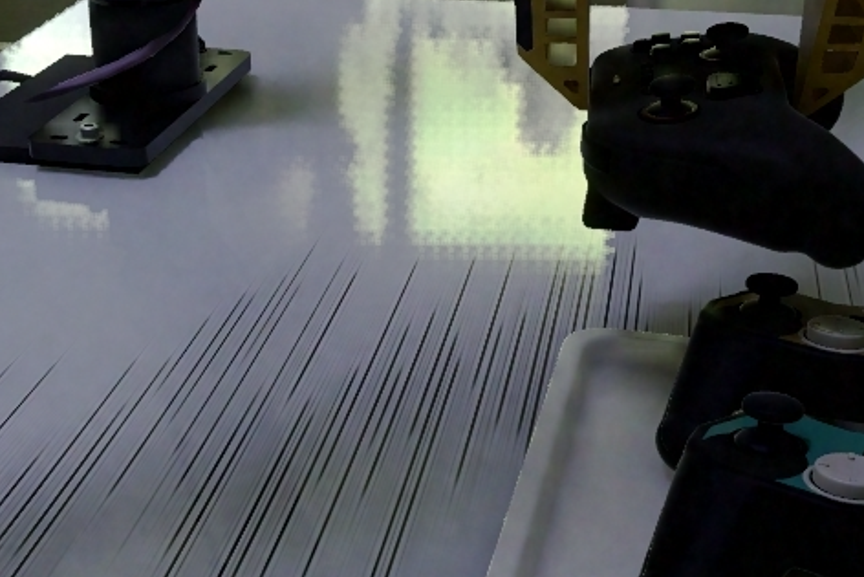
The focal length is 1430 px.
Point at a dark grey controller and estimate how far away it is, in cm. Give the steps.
Location: (702, 94)
Edges: (587, 112), (859, 157)
Size in pixels = sqrt((859 - 587)**2 + (157 - 112)**2) = 276 px
Physical size ~ 9.3 cm
Distance = focal length * physical size / size in pixels = 1430 * 9.3 / 276 = 48.2 cm
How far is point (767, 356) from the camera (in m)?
0.495
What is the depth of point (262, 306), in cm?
63.5
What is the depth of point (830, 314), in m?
0.519
